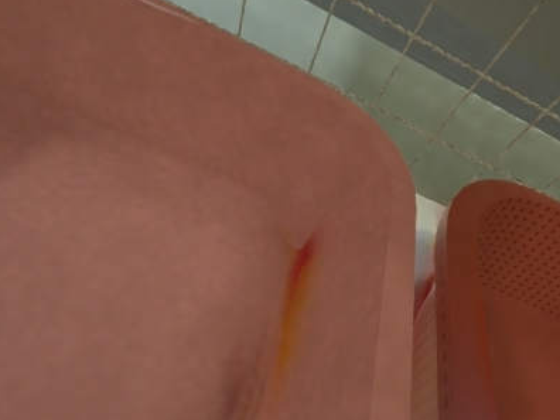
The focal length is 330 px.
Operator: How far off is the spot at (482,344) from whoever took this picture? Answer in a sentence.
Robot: The spot at (482,344) appears at a camera distance of 11.6 cm.
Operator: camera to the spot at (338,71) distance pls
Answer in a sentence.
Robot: The depth of the spot at (338,71) is 43.5 cm.
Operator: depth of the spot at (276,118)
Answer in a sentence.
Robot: The spot at (276,118) is at a depth of 21.3 cm.
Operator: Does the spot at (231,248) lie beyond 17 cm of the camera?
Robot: yes
